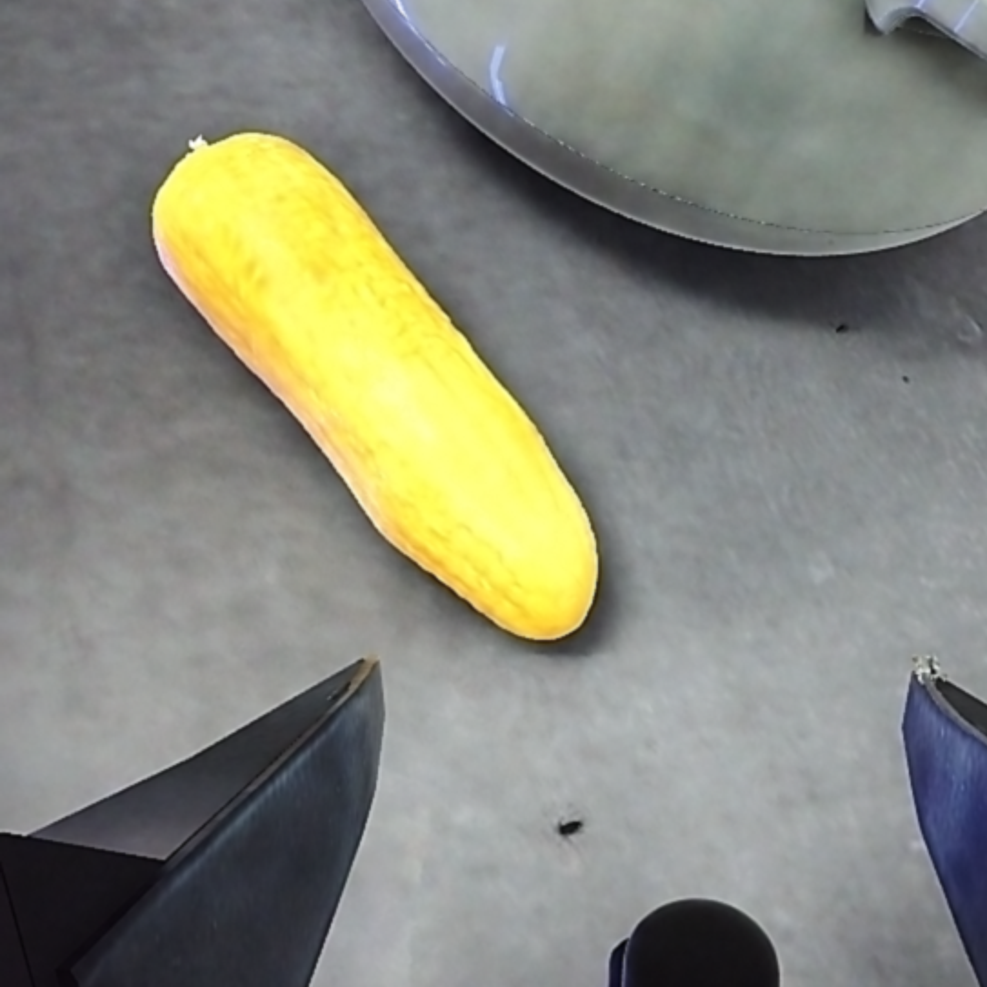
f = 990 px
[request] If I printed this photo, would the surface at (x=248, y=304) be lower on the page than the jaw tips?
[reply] No.
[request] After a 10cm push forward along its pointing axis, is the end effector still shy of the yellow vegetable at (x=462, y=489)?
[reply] No
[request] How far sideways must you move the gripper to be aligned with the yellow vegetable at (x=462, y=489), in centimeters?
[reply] I'd say 3.5cm to the left.
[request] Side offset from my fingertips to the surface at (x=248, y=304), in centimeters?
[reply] 8.0cm to the left or so.
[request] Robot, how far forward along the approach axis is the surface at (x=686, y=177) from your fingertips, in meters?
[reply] Looks like 0.128m.
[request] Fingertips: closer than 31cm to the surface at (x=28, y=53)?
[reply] Yes
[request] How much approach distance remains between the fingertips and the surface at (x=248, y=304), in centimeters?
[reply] Estimated 8.5cm.
